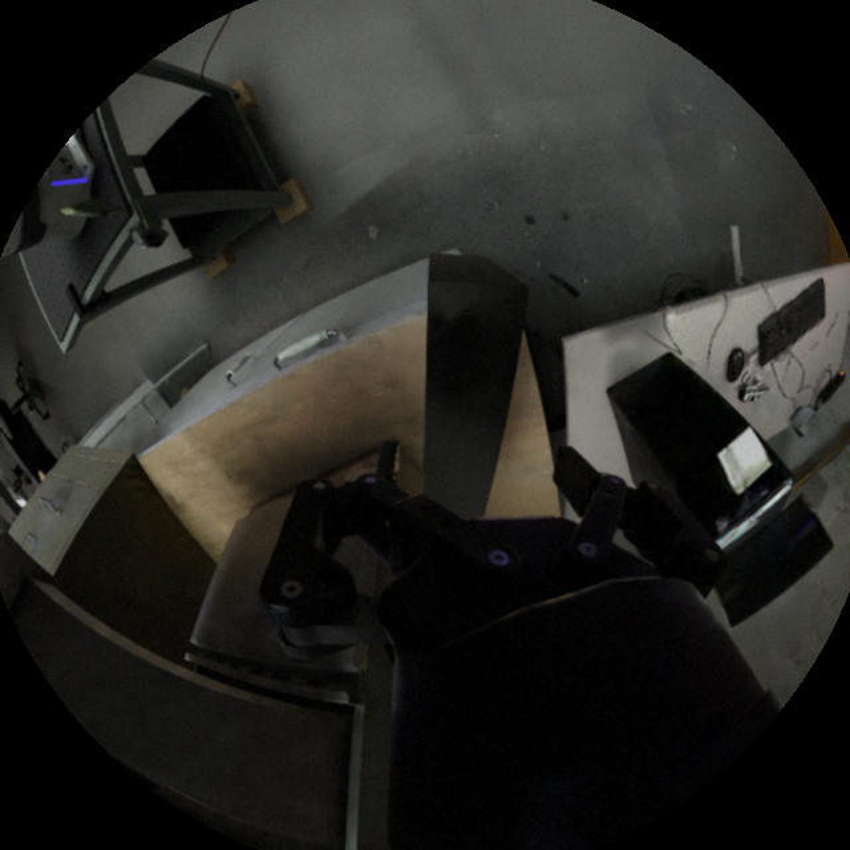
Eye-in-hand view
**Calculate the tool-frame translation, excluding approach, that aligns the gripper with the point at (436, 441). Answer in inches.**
0.7 in left / 0.9 in down

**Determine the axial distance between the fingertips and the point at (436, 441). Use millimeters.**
around 69 mm

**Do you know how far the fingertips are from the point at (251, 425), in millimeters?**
around 407 mm

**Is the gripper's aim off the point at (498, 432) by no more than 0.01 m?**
no

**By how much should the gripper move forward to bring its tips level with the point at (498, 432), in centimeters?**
around 6.5 cm

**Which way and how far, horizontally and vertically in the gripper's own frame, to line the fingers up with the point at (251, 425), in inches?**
11.7 in left / 3.1 in down

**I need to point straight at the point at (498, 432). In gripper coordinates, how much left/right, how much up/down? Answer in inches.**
1.1 in right / 0.5 in down

